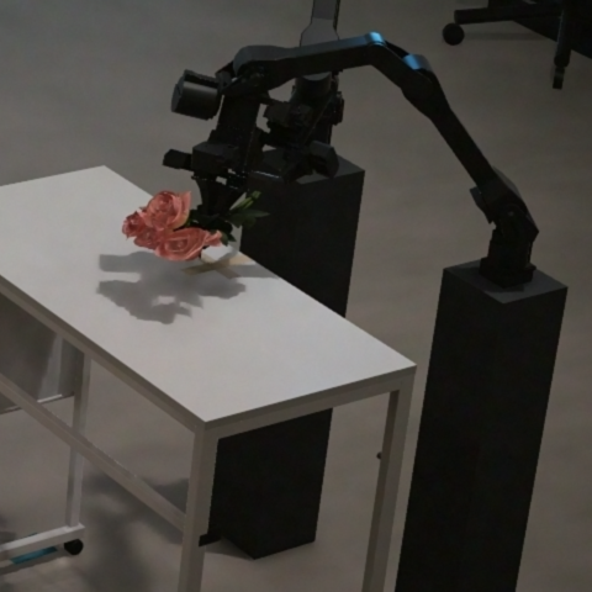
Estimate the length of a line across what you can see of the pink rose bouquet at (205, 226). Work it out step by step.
Physical span ≈ 20.4 cm
Edges: (122, 226), (252, 226)
Span in the image = 252 − 122 = 130 px
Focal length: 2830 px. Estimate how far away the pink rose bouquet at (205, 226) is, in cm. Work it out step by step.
Distance from the camera = focal length × physical span / span in the image = 2830 × 20.4 / 130 = 444.1 cm
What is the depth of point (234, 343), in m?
4.176
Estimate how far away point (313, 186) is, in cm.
476.2
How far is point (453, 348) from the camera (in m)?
4.504
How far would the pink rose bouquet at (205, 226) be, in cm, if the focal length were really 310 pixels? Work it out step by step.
Distance from the camera = focal length × physical span / span in the image = 310 × 20.4 / 130 = 48.6 cm
